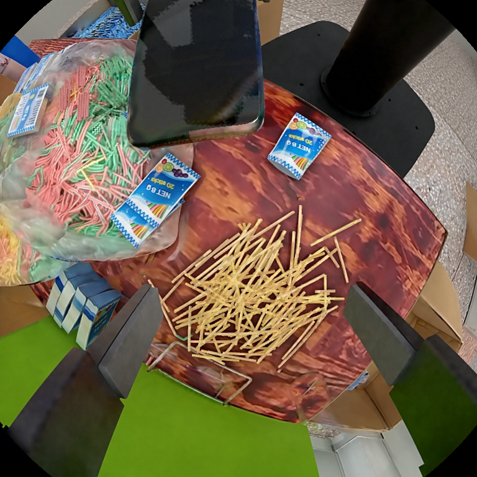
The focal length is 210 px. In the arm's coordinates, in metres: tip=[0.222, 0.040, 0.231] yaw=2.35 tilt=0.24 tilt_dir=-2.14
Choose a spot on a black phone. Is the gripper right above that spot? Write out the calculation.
Black phone: at (197, 67)
Going straight down, the gripper lands at: (252, 251)
Error right in the picture ≈ -0.028 m
Error up in the picture ≈ 0.112 m
Picture right, in the arm's axes = (cos(yaw), sin(yaw)) = (cos(2.35), sin(2.35)) = (-0.703, 0.711)
Picture up, in the arm's axes = (-sin(yaw), cos(yaw)) = (-0.711, -0.703)
Move = error right · picture right + error up · picture up = -0.028 · (-0.703, 0.711) + 0.112 · (-0.711, -0.703) = (-0.060, -0.099) m
Target = tip + move = (0.222, 0.040) + (-0.060, -0.099) = (0.162, -0.059) m
Length of the move = √((-0.060)² + (-0.099)²) = 0.116 m
Lined up (within 0.02 m)? 0.116 ≥ 0.02, so no
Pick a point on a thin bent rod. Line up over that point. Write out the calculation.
Thin bent rod: at (152, 366)
Going straight down, the gripper lands at: (252, 251)
Error right in the picture ≈ -0.139 m
Error up in the picture ≈ -0.165 m
Picture right, in the arm's axes = (cos(yaw), sin(yaw)) = (cos(2.35), sin(2.35)) = (-0.703, 0.711)
Picture up, in the arm's axes = (-sin(yaw), cos(yaw)) = (-0.711, -0.703)
Move = error right · picture right + error up · picture up = -0.139 · (-0.703, 0.711) + (-0.165) · (-0.711, -0.703) = (0.215, 0.017) m
Target = tip + move = (0.222, 0.040) + (0.215, 0.017) = (0.437, 0.057) m
Length of the move = √(0.215² + 0.017²) = 0.216 m
Lined up before the move (within 0.02 m)? 0.216 ≥ 0.02, so no
